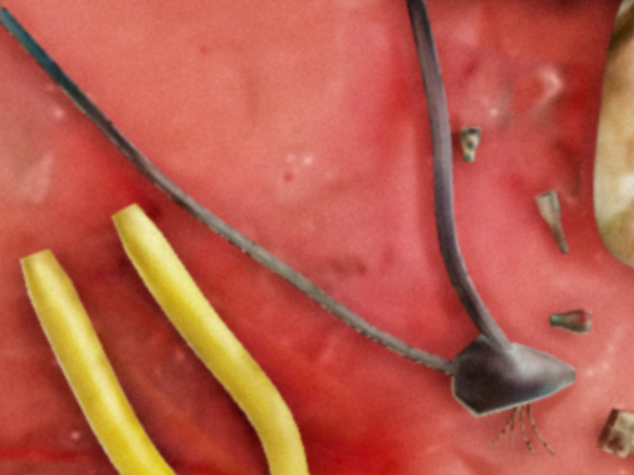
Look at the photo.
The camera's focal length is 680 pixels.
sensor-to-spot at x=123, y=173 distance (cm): 18.2
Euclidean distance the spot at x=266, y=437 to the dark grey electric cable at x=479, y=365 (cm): 6.2
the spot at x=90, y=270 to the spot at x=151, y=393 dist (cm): 3.7
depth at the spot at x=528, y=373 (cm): 18.8
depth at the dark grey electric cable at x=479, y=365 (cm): 18.6
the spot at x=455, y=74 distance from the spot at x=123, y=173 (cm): 9.3
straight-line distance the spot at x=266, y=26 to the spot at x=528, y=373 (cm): 11.8
